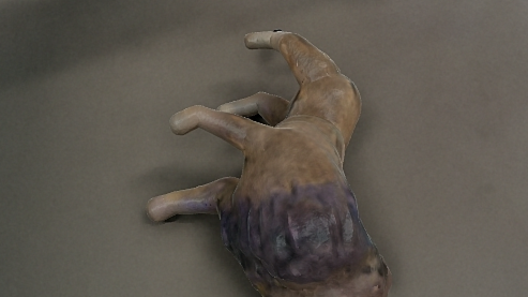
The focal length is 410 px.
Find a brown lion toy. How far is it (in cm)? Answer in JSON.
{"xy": [297, 194], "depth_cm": 10.1}
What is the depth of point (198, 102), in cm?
17.7
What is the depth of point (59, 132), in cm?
16.6
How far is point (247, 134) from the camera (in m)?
0.121
